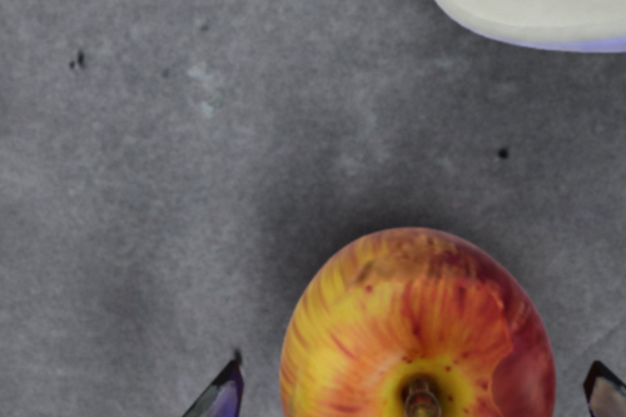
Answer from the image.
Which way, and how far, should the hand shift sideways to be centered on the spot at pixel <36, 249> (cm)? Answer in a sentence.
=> The horizontal offset in the image from the tool tip to the spot at pixel <36, 249> is 13.1 cm to the left.
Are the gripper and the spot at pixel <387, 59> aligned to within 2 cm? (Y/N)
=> N
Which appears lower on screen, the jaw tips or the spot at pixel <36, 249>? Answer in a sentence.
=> The jaw tips are lower in the photo.
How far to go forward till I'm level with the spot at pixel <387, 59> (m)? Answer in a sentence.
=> To be level with the spot at pixel <387, 59>, the gripper must still advance 0.083 m.
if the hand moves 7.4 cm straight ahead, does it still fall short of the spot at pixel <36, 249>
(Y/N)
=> N
